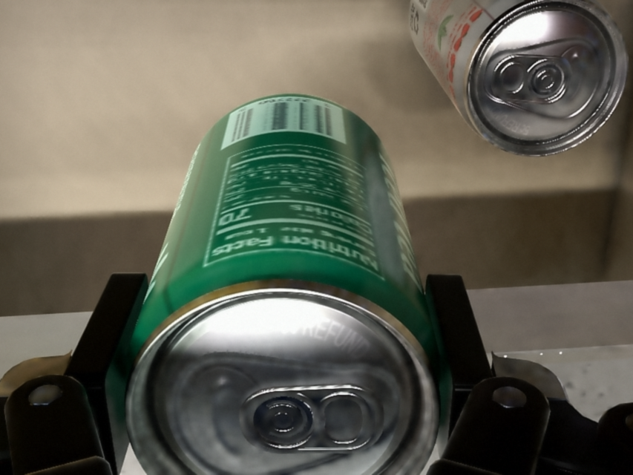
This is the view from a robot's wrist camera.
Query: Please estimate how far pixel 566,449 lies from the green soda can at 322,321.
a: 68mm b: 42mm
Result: b
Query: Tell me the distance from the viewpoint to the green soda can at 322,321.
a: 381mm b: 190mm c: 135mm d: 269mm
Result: c
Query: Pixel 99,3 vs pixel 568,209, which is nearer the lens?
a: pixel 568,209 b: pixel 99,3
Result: b
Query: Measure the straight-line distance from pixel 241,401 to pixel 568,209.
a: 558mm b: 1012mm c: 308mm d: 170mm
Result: c
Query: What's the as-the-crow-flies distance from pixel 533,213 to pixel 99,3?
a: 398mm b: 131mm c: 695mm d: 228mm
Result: d
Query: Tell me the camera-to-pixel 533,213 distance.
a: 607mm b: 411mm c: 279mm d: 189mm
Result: b
